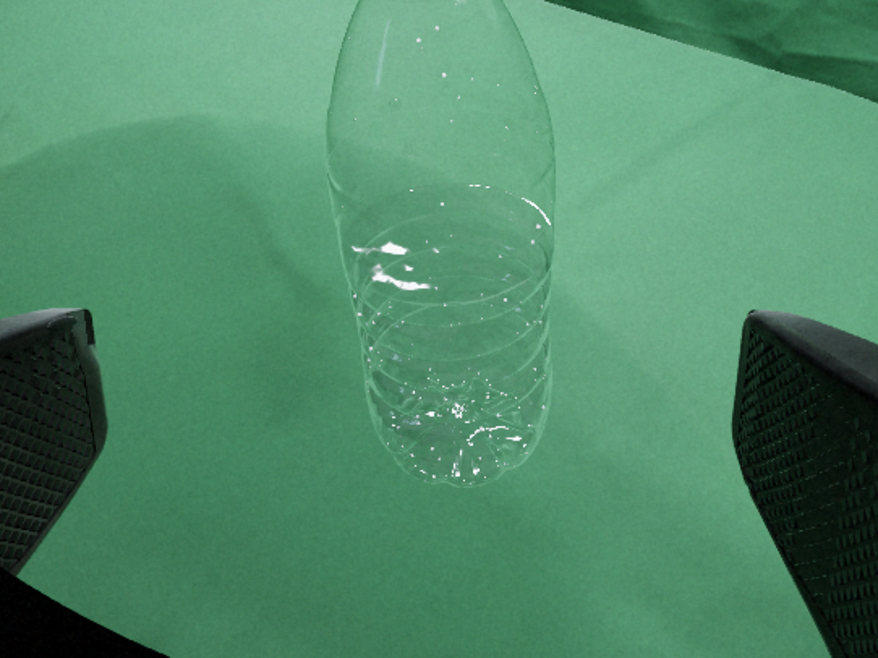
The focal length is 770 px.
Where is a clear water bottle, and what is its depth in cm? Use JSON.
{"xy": [415, 264], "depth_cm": 18.6}
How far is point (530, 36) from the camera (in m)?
0.55
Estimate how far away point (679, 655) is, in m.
0.20
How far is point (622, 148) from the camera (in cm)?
42.2
